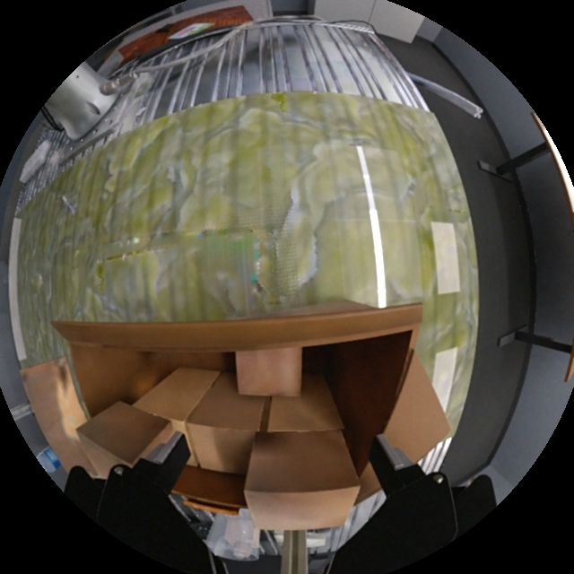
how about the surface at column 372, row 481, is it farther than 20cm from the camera no
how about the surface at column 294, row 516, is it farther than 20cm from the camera no
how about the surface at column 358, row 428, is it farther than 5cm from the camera yes
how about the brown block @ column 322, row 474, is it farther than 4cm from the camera yes
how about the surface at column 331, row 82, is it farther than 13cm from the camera yes
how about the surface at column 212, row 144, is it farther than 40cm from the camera no
